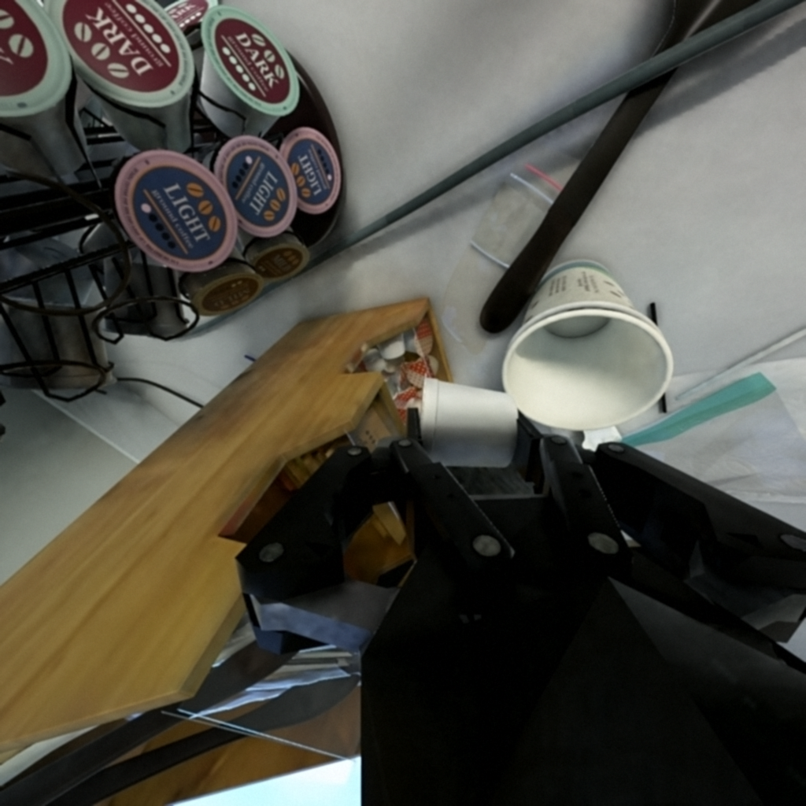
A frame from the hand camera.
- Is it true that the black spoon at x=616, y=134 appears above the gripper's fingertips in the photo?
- Yes.
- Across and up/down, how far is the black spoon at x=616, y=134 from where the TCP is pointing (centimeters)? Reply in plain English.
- Slide 9.7 centimetres right and 15.0 centimetres up.
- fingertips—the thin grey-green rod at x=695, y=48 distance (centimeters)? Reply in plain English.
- 22.0 centimetres in a straight line.
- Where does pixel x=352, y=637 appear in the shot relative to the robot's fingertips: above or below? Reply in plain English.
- Pixel x=352, y=637 appears below the robot's fingertips in the shot.
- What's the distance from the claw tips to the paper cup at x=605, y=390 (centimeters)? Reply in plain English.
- Distance is 12.7 centimetres.
